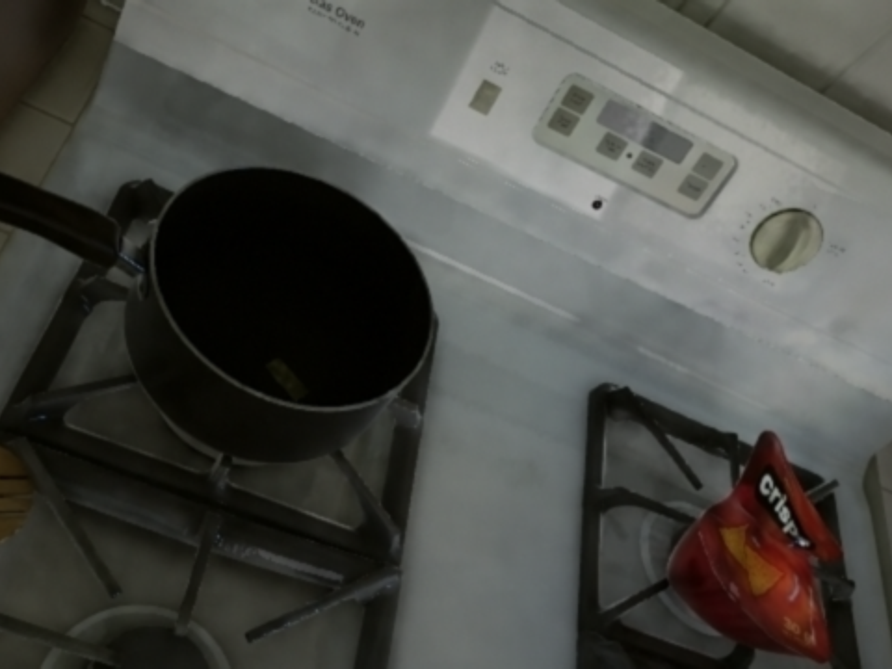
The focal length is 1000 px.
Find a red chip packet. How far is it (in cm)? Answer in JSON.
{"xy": [759, 521], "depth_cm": 71.7}
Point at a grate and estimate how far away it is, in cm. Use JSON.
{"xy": [595, 508], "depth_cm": 76.7}
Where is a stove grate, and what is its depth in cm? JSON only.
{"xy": [142, 504], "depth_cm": 60.1}
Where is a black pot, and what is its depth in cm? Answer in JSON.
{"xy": [223, 311], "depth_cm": 68.0}
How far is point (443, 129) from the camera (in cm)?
68.8
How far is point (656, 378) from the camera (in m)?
0.89
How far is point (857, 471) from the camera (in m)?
0.95
